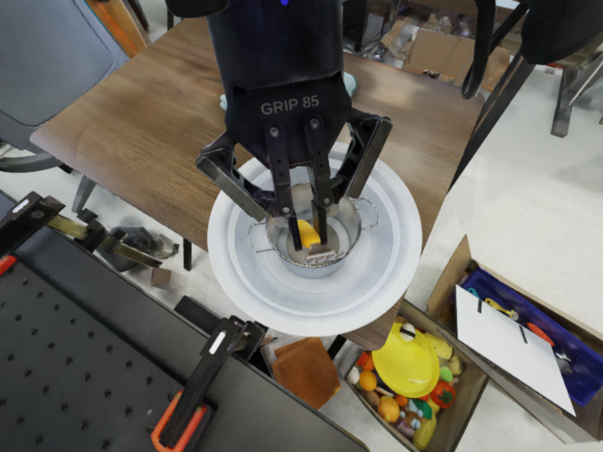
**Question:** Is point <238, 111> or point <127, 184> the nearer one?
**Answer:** point <238, 111>

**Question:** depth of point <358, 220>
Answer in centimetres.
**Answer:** 24.2 cm

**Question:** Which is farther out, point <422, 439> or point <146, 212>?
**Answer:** point <422, 439>

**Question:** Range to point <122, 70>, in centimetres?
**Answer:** 47.1 cm

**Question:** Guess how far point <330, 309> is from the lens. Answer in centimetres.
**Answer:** 23.4 cm

